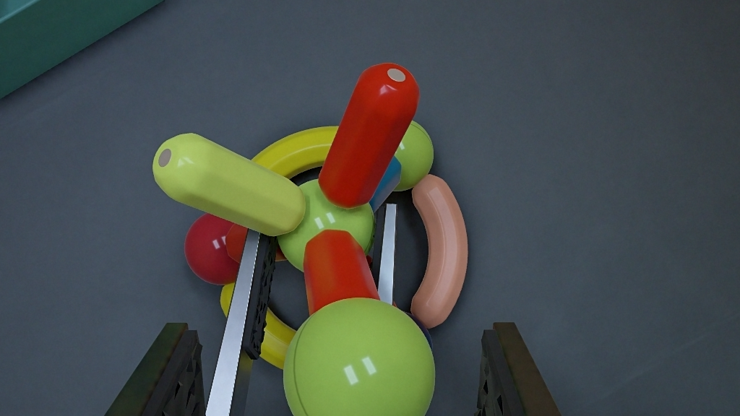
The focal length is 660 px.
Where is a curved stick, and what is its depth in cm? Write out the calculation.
Pixel: (435, 309)
Opposite edges: (438, 324), (440, 178)
Size in pixels = sqrt((440 - 438)**2 + (324 - 178)**2) = 146 px
True size ~ 6.5 cm
Depth = focal length * true size / size in pixels = 660 * 6.5 / 146 = 29.4 cm
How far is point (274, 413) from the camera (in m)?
0.304
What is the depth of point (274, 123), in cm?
32.8
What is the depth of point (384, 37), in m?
0.335
